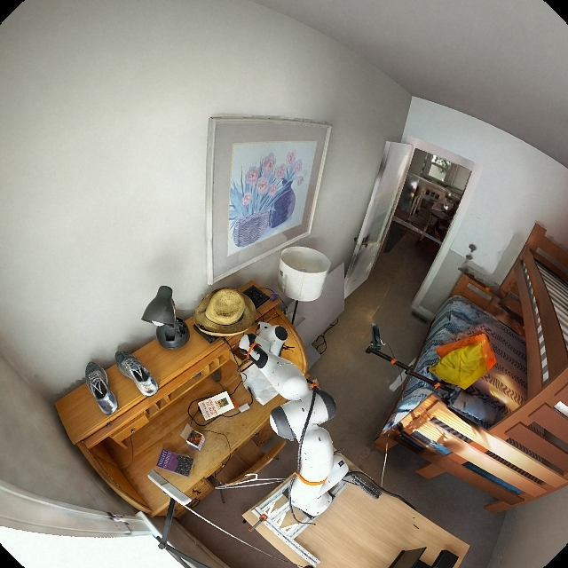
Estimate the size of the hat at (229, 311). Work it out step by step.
Actual size ≈ 31.7 cm
Edge pixels: (194, 311), (256, 311)
Size in pixels = 256 - 194 = 62 px
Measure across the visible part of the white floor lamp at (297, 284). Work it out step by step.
Actual size ≈ 29.3 cm
Edge pixels: (277, 278), (321, 293)
Size in pixels = √((321 - 277)² + (293 - 278)²) = 46 px
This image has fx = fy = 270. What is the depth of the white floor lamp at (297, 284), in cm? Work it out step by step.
Distance from the camera = focal length × actual size / size in pixels = 270 × 29.3 / 46 = 172.0 cm
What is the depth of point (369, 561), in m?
0.718
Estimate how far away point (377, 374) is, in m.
2.510
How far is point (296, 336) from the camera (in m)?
1.468
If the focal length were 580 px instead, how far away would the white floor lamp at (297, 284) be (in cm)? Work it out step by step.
Distance from the camera = focal length × actual size / size in pixels = 580 × 29.3 / 46 = 369.4 cm
